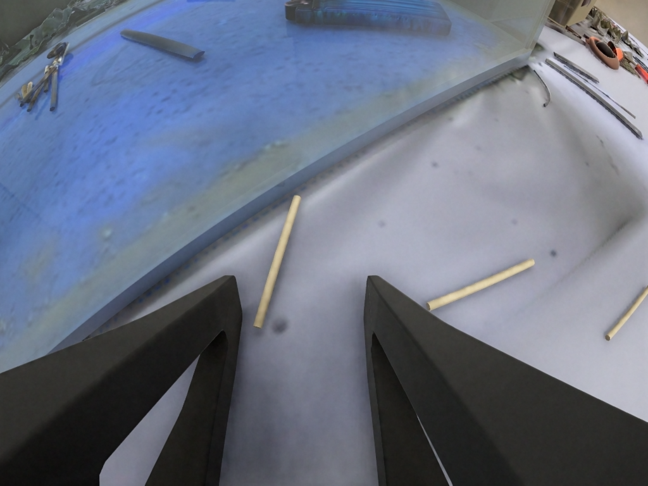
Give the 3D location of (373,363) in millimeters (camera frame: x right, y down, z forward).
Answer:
(11, 27, 66)

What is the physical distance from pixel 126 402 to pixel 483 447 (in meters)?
0.04

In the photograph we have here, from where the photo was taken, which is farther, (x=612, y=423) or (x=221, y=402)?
(x=221, y=402)

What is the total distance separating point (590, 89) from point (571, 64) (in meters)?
0.02

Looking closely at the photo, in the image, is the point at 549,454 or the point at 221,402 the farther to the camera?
the point at 221,402

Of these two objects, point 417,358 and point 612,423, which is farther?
point 417,358

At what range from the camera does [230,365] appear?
70 mm

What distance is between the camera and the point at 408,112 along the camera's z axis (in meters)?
0.11

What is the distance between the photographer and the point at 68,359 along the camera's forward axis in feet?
0.09

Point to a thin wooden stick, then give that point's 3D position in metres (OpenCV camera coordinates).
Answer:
[296, 200], at (-0.008, -0.013, 0.096)

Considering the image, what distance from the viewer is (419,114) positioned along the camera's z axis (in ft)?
0.38

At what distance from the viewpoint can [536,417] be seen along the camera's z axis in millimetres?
21

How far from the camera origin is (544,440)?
0.057 feet

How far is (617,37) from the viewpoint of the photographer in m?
0.19

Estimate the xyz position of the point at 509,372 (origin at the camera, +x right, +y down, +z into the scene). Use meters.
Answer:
(0.020, 0.014, 0.029)

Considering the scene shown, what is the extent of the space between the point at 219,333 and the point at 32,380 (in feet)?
0.15

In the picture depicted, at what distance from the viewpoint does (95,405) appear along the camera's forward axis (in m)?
0.03

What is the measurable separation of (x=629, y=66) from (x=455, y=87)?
0.27 meters
